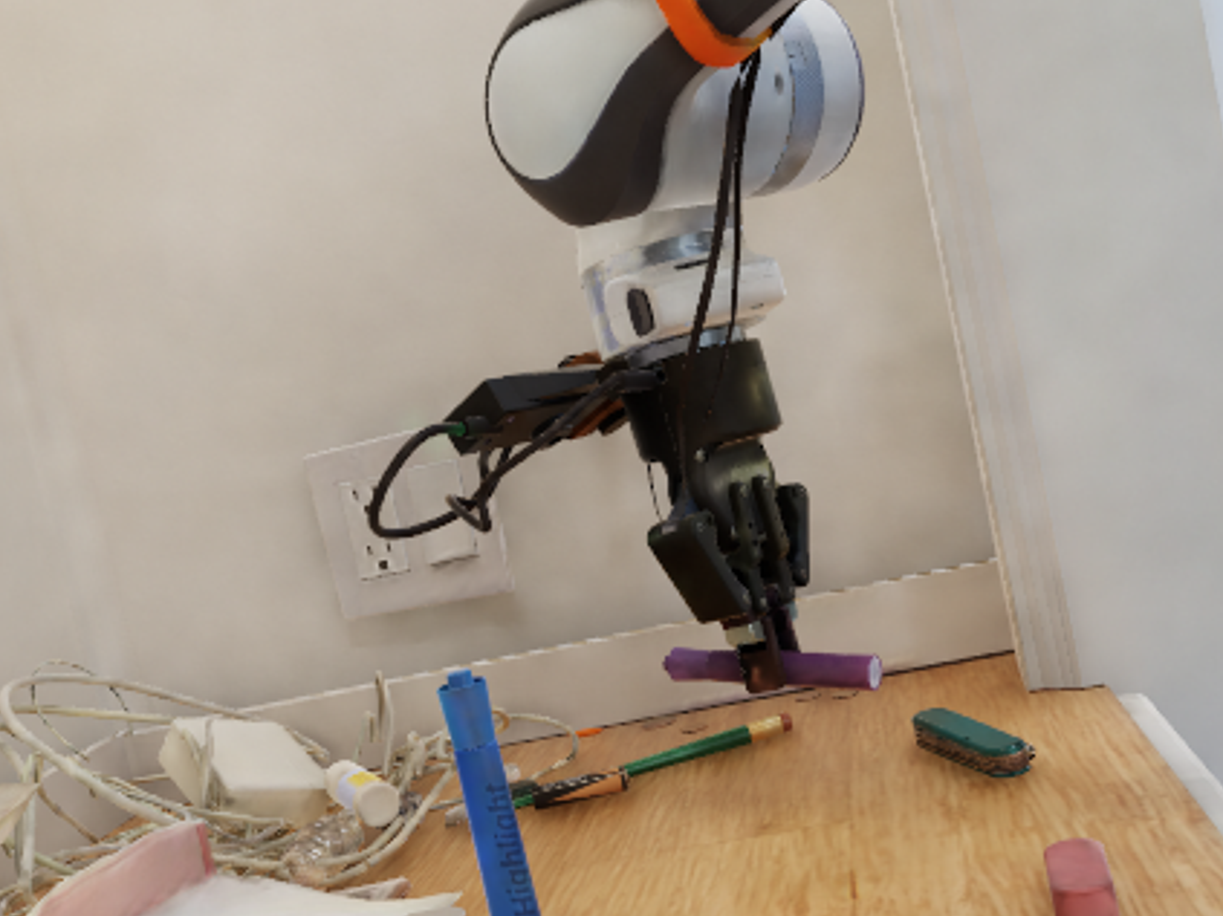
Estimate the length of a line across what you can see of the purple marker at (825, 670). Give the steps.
Real span ≈ 4.9 cm
Edge pixels: (783, 669), (881, 672)
Apparent span = √((881 - 783)² + (672 - 669)²) = 98 px
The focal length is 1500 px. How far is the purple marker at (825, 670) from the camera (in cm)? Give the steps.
Depth = focal length · real span / apparent span = 1500 · 4.9 / 98 = 75.0 cm
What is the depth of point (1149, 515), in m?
0.775
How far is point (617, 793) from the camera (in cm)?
78.4
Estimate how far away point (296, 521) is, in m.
0.959
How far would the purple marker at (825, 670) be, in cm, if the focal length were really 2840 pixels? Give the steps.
Depth = focal length · real span / apparent span = 2840 · 4.9 / 98 = 142.0 cm
